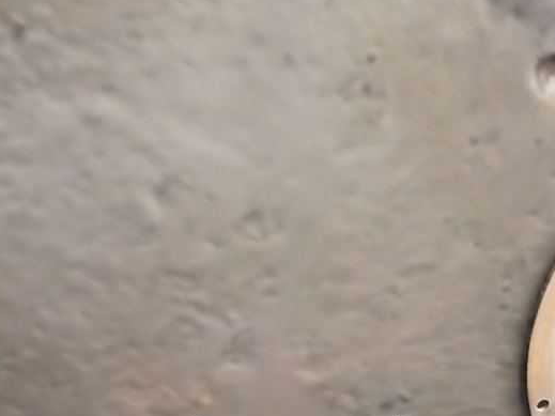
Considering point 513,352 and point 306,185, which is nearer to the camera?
point 306,185

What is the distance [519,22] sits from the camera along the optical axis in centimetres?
18.0

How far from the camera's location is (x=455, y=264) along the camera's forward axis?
198 millimetres

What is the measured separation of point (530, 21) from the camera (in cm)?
18.0

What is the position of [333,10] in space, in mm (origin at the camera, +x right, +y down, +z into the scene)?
(13, -46, 169)

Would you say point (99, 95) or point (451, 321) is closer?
point (99, 95)

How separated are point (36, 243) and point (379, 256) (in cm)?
8.7

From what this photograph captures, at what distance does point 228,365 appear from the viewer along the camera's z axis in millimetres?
192

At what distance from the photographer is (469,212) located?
19.4 cm

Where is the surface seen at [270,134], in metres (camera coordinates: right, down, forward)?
(-0.002, -0.018, 0.176)

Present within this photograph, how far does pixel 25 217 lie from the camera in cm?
16.8

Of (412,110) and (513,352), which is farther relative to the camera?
(513,352)

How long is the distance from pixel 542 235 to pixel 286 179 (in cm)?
7.7

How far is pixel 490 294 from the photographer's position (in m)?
0.203

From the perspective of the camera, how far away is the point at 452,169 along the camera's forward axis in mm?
189

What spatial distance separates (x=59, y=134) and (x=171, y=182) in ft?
0.091

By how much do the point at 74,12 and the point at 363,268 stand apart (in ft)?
0.313
